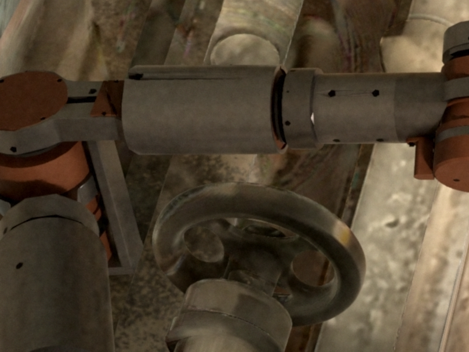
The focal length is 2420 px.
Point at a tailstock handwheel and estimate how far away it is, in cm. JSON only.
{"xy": [264, 257], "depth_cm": 172.0}
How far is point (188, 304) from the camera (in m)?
1.684
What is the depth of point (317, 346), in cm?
188.6
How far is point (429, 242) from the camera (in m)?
2.017
